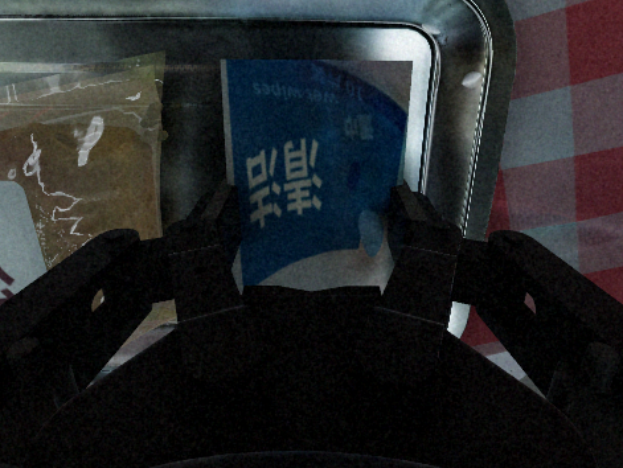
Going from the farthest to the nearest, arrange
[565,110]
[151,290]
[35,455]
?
[565,110] → [151,290] → [35,455]

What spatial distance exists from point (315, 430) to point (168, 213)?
0.437 feet

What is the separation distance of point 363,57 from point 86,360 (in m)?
0.127

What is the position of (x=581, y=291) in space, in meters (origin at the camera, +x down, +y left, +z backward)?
(0.012, -0.058, -0.088)

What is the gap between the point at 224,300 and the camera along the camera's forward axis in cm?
7.8

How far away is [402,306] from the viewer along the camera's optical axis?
7.7 cm

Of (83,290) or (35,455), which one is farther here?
(83,290)

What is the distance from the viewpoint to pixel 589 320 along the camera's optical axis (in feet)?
0.264

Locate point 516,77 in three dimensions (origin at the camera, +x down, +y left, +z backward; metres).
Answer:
(-0.061, -0.079, -0.147)

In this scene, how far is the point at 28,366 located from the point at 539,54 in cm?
17.8

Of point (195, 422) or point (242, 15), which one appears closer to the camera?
point (195, 422)

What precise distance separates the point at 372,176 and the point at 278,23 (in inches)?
2.56

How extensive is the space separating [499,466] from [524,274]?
50 millimetres

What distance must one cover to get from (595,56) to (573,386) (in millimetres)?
130

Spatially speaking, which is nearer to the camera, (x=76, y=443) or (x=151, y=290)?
(x=76, y=443)

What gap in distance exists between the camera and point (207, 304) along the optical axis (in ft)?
0.254

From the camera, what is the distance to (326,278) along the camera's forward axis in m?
0.157

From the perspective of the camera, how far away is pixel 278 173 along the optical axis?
135 mm

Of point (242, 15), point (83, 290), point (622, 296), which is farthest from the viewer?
point (622, 296)

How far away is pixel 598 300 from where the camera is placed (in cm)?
8.6

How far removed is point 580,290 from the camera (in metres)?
0.089

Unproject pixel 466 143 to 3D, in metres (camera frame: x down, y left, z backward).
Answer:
(-0.034, -0.057, -0.145)

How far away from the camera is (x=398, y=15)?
5.18 inches
